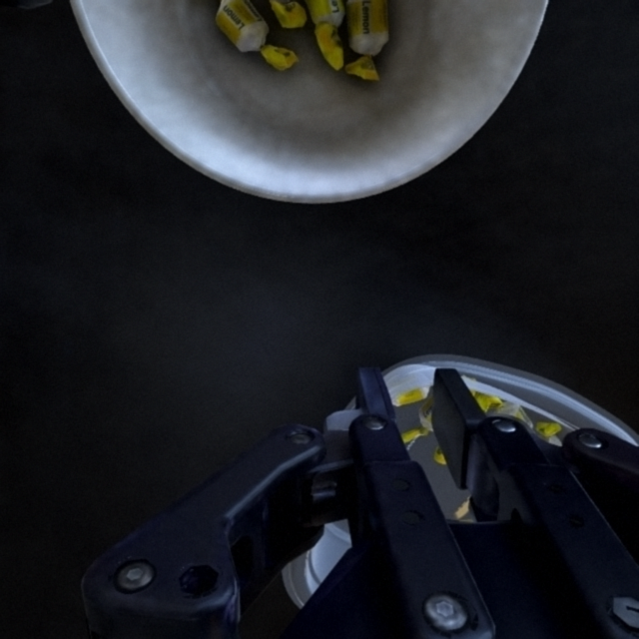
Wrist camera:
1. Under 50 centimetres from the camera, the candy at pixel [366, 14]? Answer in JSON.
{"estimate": true}
